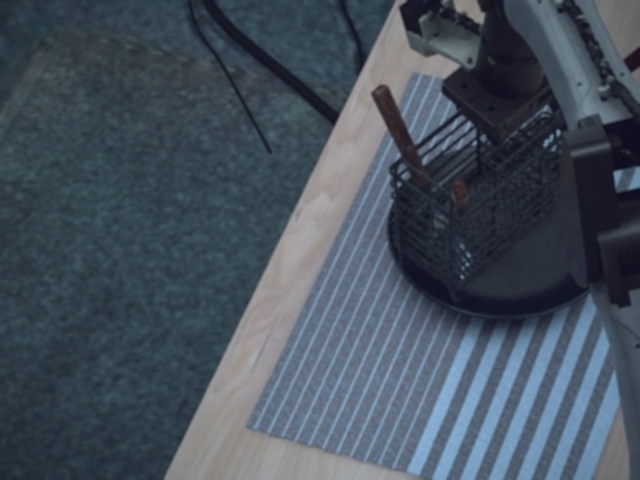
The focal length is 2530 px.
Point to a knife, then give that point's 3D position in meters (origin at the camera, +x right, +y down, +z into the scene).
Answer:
[458, 203], at (0.113, -0.030, 2.057)

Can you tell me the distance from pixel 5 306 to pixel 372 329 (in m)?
1.012

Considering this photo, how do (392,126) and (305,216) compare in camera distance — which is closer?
(392,126)

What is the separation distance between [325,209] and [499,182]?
18.7cm

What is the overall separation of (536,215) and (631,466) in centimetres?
36.3

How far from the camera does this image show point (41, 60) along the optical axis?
3.434 metres

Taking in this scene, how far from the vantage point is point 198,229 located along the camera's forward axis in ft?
10.567

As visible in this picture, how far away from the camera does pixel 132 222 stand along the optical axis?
3.234 metres

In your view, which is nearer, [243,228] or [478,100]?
[478,100]

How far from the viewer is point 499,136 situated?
209.1 centimetres

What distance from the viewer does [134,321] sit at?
3127mm

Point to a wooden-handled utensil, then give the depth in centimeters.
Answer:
(385, 107), 211.2 centimeters

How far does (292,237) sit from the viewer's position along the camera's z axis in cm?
231.9

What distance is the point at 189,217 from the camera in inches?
127.36

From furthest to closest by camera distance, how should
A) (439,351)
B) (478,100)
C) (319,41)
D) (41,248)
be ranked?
(319,41) → (41,248) → (439,351) → (478,100)

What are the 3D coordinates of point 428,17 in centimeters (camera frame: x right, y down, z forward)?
(9.1, -18.7, 212.7)

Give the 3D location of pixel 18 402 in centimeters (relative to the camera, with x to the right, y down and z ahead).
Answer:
(-36.4, 19.6, 305.3)

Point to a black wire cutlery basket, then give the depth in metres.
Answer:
(490, 250), 2.176 metres

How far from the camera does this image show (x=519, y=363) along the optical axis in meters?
2.208

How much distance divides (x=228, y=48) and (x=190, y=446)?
52.60 inches
